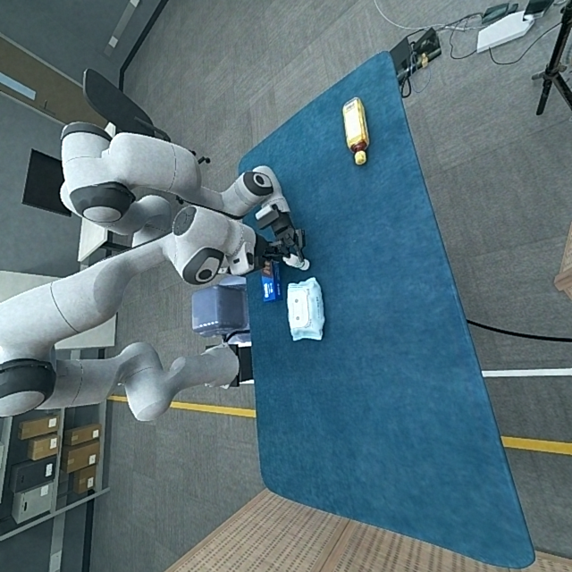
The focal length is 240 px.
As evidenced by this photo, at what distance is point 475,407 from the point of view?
0.550m

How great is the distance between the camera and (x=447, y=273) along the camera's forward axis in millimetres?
617

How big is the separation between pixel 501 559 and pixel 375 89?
4.132 feet

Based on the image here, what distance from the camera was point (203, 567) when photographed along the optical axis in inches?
35.16

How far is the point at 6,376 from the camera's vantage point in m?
0.409

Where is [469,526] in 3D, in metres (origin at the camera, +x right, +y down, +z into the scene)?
(0.403, 0.528, 0.530)

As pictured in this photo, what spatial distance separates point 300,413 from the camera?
80.6 centimetres

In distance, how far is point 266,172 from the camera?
2.632 ft

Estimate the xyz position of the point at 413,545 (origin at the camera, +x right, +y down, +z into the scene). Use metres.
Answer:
(0.500, 1.019, 0.949)

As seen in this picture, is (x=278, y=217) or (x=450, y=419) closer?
(x=450, y=419)

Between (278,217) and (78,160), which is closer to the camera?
(78,160)

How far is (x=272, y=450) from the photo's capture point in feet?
2.792

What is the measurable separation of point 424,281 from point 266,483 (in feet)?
2.798

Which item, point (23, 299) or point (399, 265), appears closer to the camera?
point (23, 299)

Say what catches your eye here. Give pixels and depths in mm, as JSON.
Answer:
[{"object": "yellow bottle", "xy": [357, 136], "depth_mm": 756}]

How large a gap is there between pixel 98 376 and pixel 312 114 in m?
1.122

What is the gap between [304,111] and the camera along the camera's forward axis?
978mm

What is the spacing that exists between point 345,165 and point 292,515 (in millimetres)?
1518
